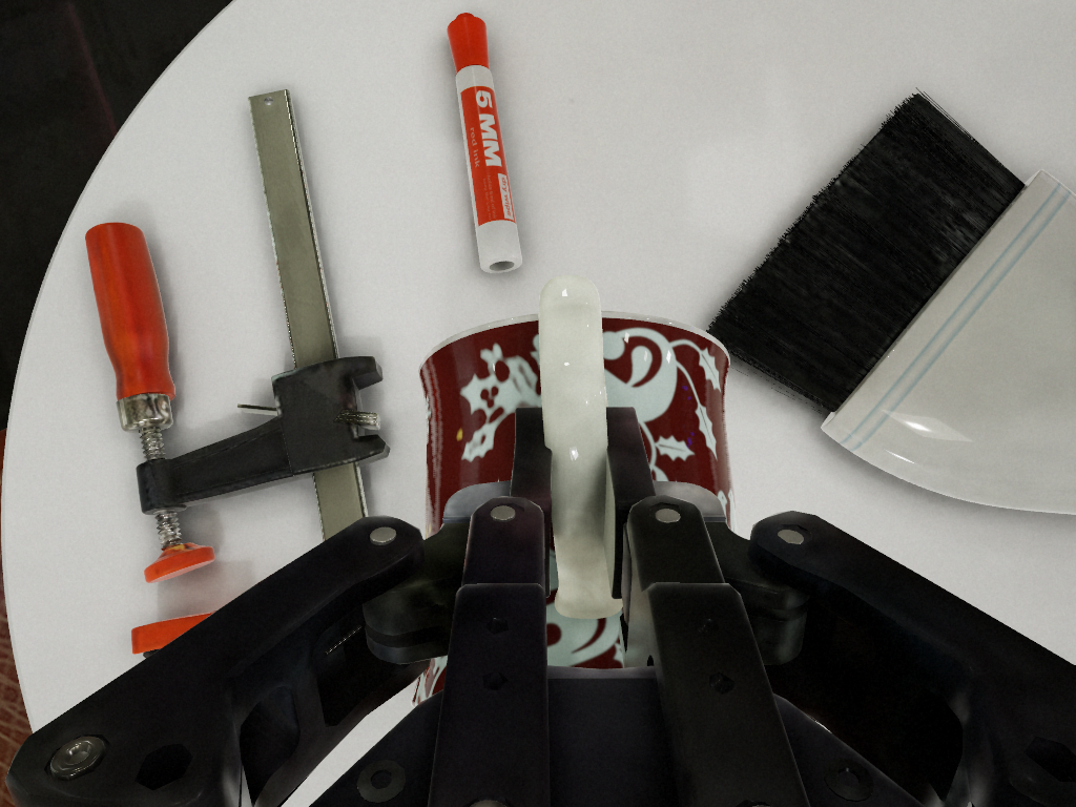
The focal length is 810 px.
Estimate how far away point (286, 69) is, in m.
0.38
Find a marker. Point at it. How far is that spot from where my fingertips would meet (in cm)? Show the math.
Where the fingertips would meet: at (574, 447), depth: about 17.3 cm
Marker: at (484, 148), depth: about 35.0 cm
Forward = object depth - fingertip depth = 35.0 - 17.3 = 17.7 cm
Right of the fingertips: about -3.1 cm
Down from the fingertips: about -12.0 cm
Distance = sqrt(forward^2 + right^2 + down^2) = sqrt(17.7^2 + (-3.1)^2 + (-12.0)^2) = 21.6 cm
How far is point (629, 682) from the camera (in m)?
0.10
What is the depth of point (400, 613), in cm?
12.2
